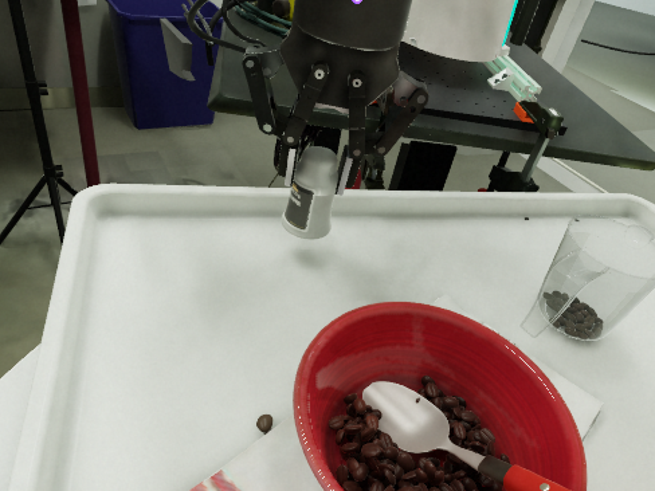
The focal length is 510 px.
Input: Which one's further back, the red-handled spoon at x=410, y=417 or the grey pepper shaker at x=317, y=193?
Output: the grey pepper shaker
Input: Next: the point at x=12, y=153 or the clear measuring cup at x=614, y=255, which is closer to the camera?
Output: the clear measuring cup at x=614, y=255
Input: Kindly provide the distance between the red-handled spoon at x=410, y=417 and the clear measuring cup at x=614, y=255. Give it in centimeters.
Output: roughly 25.2 cm
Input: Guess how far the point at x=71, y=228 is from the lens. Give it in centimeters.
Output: roughly 39.4 cm
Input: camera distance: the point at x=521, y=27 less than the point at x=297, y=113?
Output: no
